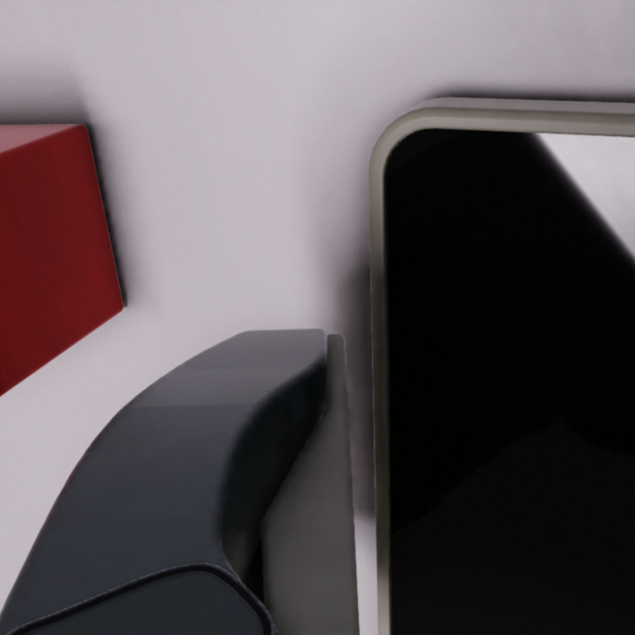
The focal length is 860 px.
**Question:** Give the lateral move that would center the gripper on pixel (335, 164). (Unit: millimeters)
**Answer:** 16 to the left

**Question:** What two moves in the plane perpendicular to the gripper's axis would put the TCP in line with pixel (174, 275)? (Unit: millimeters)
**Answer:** 49 to the left and 24 up

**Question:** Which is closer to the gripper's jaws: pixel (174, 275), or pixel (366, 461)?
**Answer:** pixel (366, 461)

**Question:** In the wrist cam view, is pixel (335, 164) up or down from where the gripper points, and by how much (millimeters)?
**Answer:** 51 up

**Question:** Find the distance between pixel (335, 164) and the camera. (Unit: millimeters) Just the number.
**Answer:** 150

